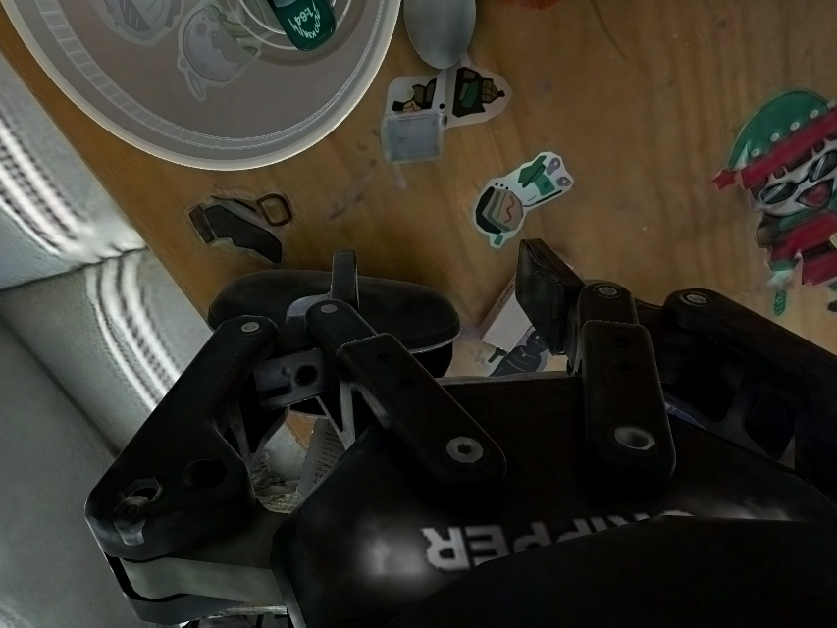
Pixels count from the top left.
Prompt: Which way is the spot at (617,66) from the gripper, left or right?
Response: right

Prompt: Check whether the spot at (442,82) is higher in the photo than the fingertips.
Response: Yes.

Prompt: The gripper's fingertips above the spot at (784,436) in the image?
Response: Yes.

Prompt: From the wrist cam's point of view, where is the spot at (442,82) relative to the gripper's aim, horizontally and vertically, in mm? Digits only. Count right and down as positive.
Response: [26, -43]

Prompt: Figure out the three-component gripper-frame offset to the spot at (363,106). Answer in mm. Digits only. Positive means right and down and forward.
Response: [-17, -31, 153]

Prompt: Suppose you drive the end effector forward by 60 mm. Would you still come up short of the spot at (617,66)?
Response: Yes.

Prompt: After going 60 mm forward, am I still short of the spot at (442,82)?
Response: Yes.

